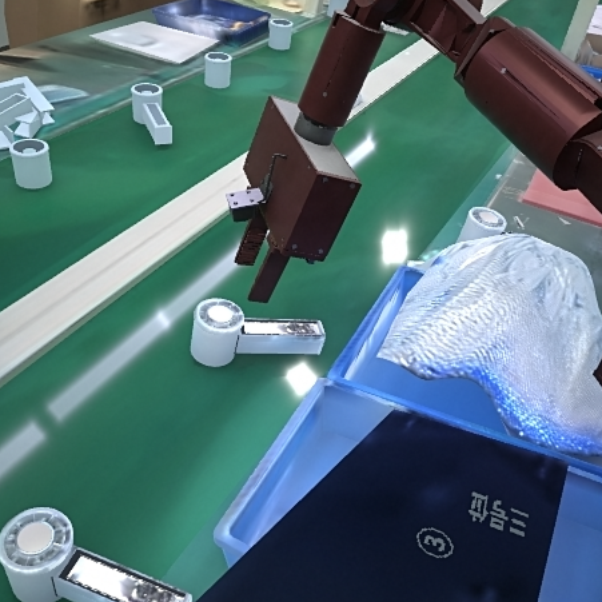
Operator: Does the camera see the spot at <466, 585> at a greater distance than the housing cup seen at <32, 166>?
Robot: nope
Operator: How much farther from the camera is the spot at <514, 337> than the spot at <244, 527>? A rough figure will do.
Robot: ~17cm
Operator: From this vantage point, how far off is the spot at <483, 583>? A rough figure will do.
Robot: ~48cm
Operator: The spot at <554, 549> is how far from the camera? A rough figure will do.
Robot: ~59cm
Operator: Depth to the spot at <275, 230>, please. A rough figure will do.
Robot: ~59cm
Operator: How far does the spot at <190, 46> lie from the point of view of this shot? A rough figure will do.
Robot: ~149cm
